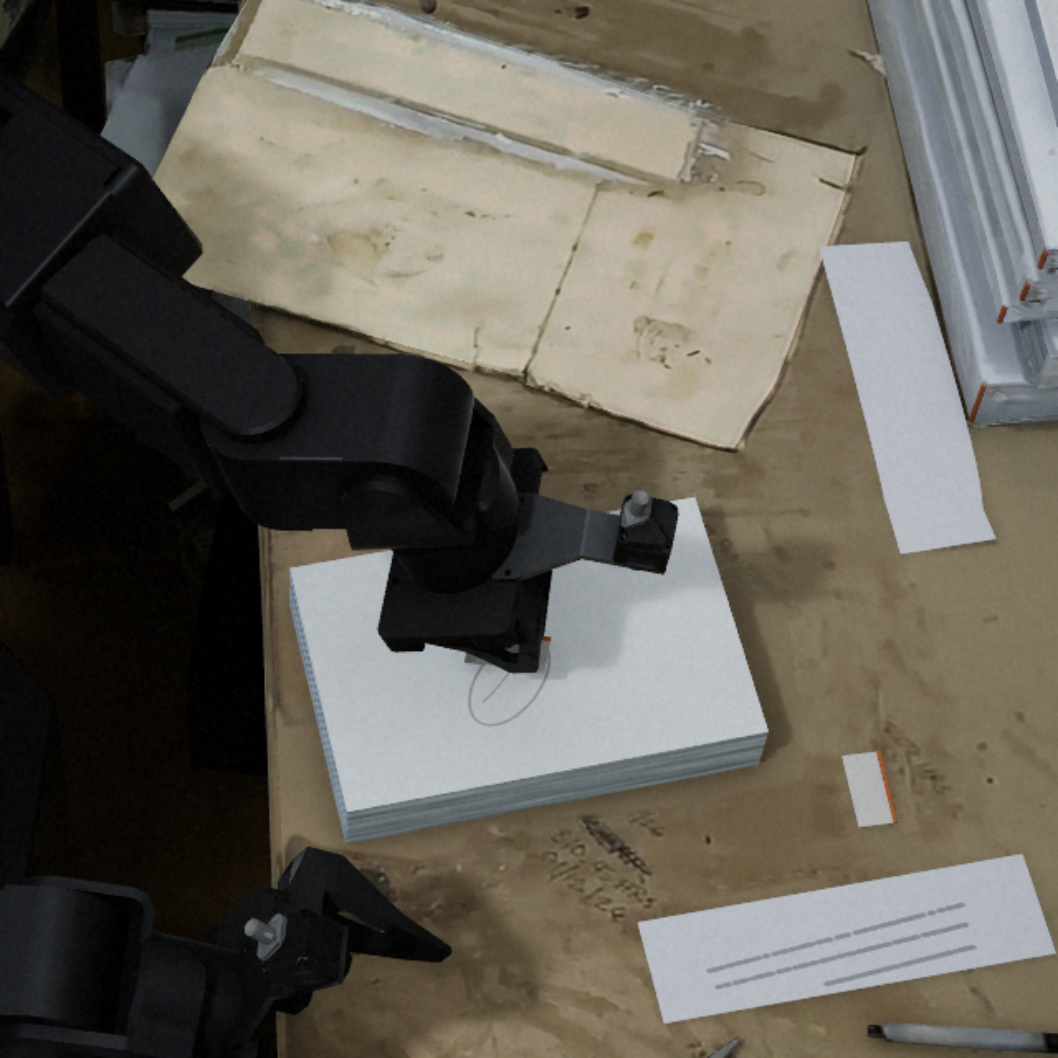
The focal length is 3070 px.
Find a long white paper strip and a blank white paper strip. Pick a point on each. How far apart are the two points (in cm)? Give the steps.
Long white paper strip: at (739, 962), depth: about 149.6 cm
Blank white paper strip: at (946, 496), depth: about 164.1 cm
Gap across the image: about 25.8 cm
Depth gap = 164.1 - 149.6 = 14.5 cm
Distance = sqrt(gap across the image^2 + depth gap^2) = sqrt(25.8^2 + 14.5^2) = 29.6 cm
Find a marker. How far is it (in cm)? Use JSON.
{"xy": [944, 1038], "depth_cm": 147.7}
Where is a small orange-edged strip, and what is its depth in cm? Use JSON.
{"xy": [865, 769], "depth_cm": 155.5}
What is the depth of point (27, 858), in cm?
204.0
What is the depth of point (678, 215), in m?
1.722
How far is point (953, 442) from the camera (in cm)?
165.9
